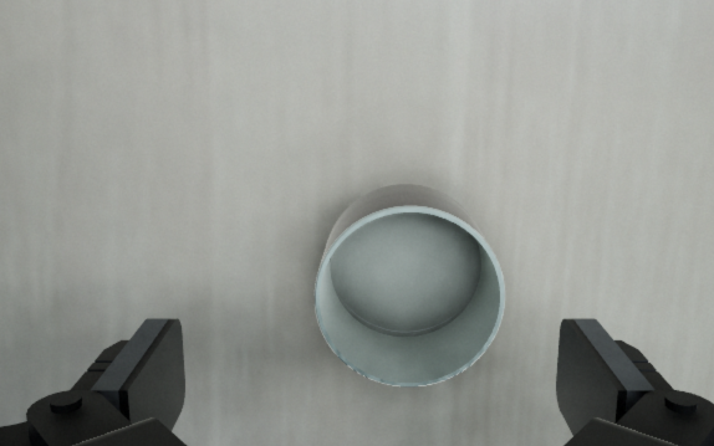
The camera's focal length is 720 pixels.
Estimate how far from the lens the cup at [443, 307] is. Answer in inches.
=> 10.2 inches
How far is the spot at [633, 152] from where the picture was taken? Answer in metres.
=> 0.249 metres
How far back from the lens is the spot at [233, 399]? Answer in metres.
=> 0.274 metres
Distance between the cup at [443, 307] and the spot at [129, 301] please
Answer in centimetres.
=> 11.4 centimetres
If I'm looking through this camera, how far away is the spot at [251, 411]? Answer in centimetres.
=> 27.5 centimetres
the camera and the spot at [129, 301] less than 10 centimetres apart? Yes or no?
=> No
